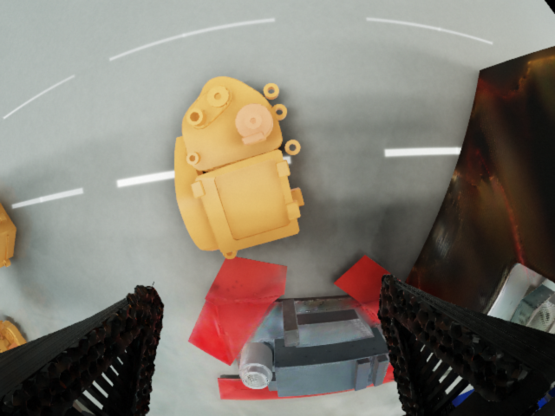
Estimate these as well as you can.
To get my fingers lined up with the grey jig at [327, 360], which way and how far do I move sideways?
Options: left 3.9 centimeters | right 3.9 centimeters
right 3.9 centimeters

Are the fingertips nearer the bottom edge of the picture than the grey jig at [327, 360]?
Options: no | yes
no

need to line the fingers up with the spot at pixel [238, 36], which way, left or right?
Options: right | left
left

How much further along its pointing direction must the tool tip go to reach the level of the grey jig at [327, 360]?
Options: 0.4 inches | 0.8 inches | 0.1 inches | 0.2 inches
0.8 inches

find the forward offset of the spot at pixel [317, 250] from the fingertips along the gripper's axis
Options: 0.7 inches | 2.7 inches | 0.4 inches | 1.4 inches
2.7 inches

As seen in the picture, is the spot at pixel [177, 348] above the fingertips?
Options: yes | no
no

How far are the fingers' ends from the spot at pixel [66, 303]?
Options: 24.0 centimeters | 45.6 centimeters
24.0 centimeters

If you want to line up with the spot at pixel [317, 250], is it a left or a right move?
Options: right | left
right

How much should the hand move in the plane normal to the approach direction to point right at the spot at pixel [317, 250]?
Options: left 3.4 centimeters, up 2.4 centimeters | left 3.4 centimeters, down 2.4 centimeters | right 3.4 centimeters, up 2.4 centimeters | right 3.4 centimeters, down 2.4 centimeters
right 3.4 centimeters, down 2.4 centimeters

